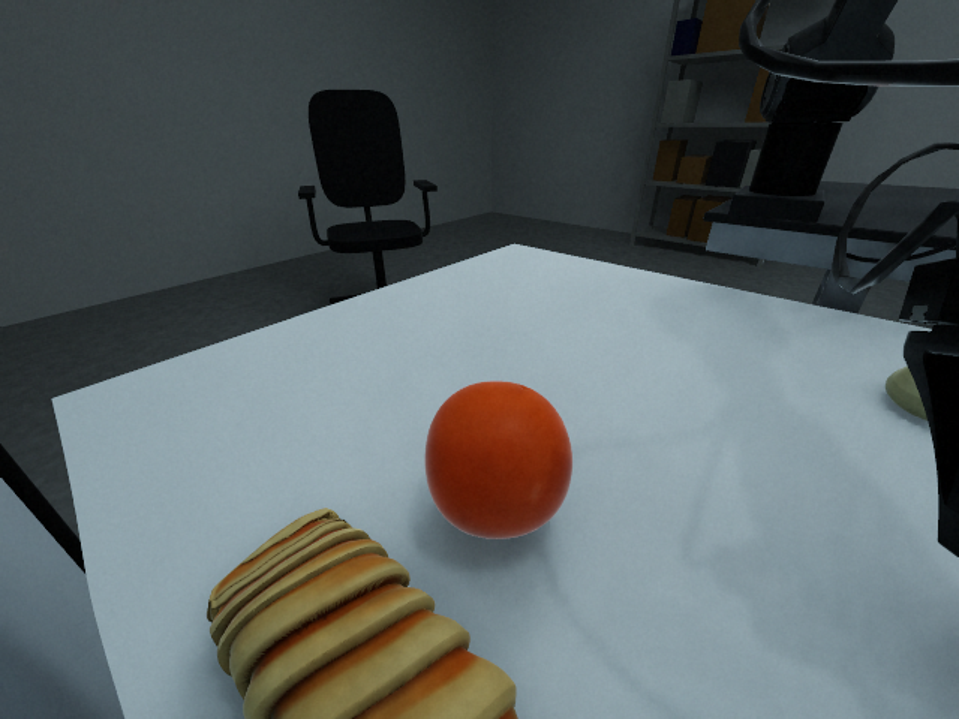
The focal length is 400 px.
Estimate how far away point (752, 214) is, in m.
0.496
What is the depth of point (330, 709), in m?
0.110
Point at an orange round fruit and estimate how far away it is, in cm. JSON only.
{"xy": [484, 489], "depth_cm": 16.9}
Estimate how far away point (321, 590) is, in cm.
13.6
